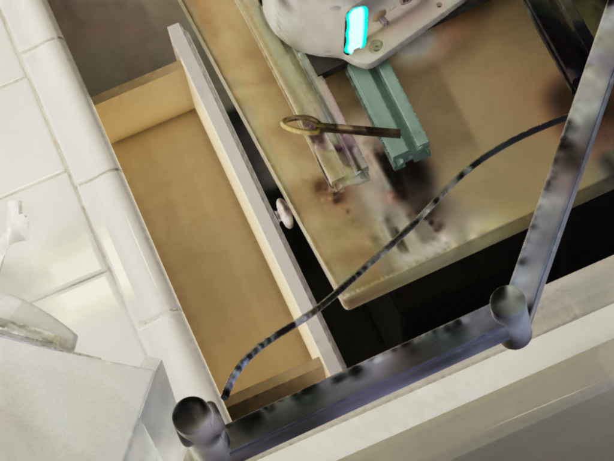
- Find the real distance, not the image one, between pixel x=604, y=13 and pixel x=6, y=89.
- Around 0.70 meters, point to point.
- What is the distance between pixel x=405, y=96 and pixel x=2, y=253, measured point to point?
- I'd say 0.45 meters.
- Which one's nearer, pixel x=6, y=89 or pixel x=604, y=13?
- Pixel x=604, y=13 is closer to the camera.
